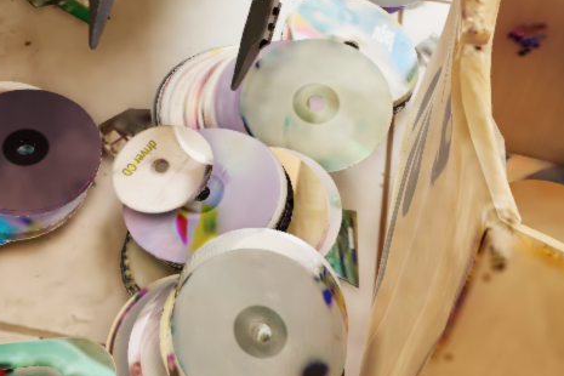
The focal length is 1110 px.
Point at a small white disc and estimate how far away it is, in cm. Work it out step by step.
Position in the image: (174, 143)
Edges: (114, 192), (208, 145)
Size in the image = √((208 − 114)² + (192 − 145)²) = 105 px
Actual size ≈ 8.0 cm
Distance = focal length × actual size / size in the image = 1110 × 8.0 / 105 = 84.6 cm
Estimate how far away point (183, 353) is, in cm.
70.9
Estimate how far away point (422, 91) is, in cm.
81.1
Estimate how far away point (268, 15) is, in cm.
67.0
